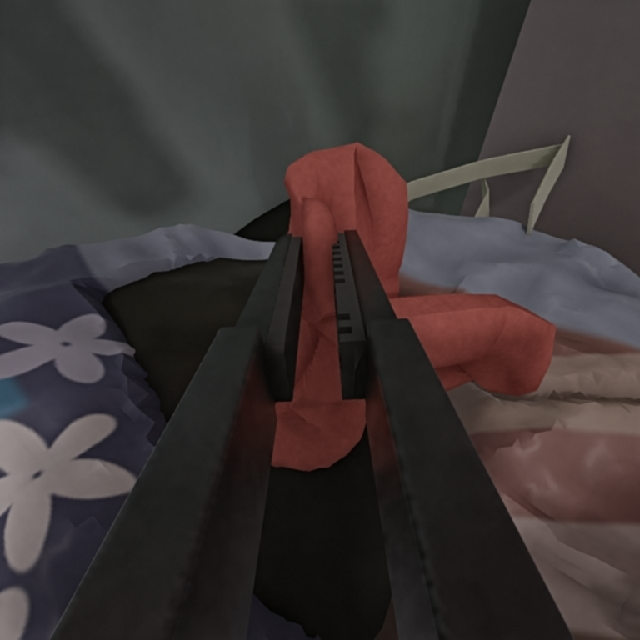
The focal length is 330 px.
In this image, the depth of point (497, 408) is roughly 163 mm.
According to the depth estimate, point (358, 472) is 144 mm from the camera.
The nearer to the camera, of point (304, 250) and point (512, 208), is point (304, 250).
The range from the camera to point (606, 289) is 197 mm.
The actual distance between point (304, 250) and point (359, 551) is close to 115 mm.
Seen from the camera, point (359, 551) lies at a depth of 125 mm.
